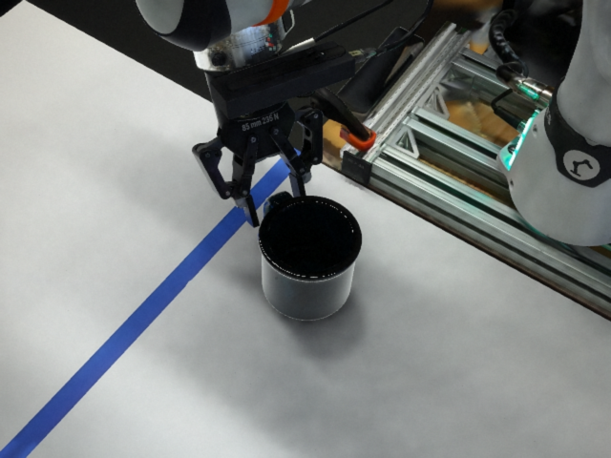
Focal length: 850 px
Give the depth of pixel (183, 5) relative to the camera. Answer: Around 0.65 metres.
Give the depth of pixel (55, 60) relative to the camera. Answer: Around 1.11 metres.
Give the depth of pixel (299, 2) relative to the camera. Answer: Around 0.73 metres.
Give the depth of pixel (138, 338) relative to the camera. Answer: Around 0.88 metres.
